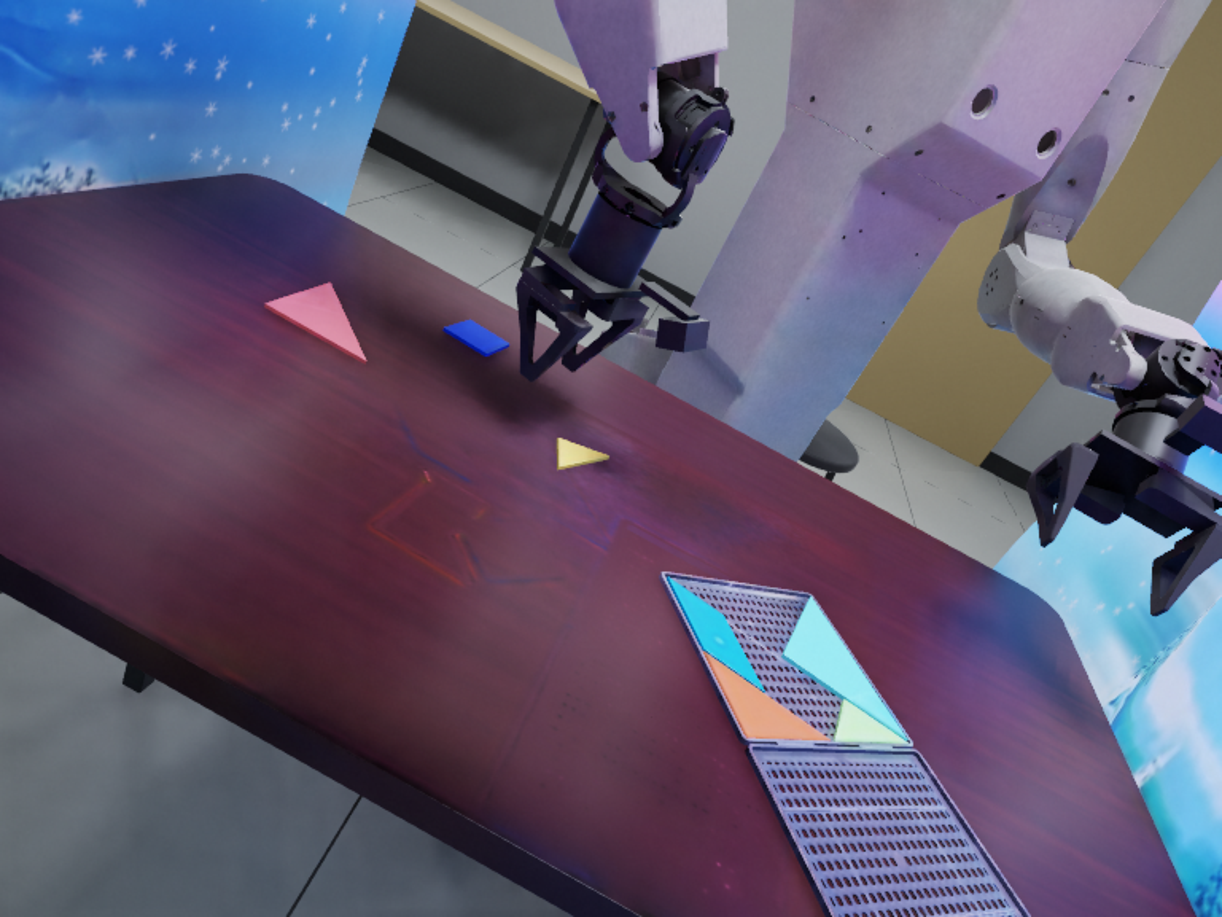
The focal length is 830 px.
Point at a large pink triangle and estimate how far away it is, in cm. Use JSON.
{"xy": [330, 316], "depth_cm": 70.5}
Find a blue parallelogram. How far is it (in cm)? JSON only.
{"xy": [702, 620], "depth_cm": 57.3}
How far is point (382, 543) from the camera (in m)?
0.502
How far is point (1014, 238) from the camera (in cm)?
112.3
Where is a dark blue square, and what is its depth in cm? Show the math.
Location: (471, 330)
Opposite edges: (455, 324), (499, 351)
Apparent span = √((499 - 455)² + (351 - 324)²) = 52 px
Real span ≈ 5.1 cm
Distance from the camera = focal length × real span / apparent span = 830 × 5.1 / 52 = 81.4 cm
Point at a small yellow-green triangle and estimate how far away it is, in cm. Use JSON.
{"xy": [847, 728], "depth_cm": 54.3}
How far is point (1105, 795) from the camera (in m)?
0.623
